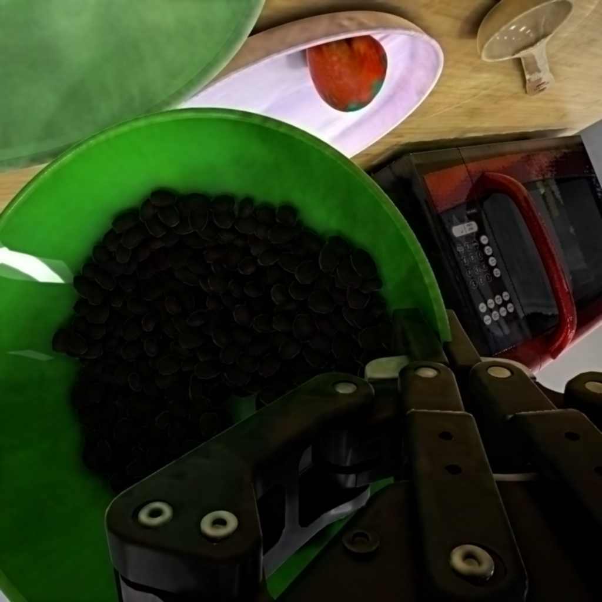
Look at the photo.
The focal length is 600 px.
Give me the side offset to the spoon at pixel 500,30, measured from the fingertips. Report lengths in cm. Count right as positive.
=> +9.1
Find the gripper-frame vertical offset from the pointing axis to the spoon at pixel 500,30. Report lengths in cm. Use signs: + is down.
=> -9.6
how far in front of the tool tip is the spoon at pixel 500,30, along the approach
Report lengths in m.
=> 0.266
